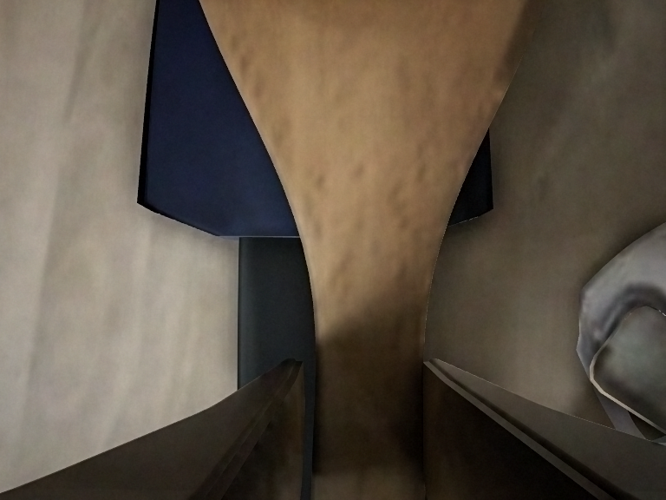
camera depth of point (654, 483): 3.7 cm
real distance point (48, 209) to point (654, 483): 12.5 cm
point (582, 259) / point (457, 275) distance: 2.7 cm
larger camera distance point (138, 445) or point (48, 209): point (48, 209)
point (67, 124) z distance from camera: 13.3 cm
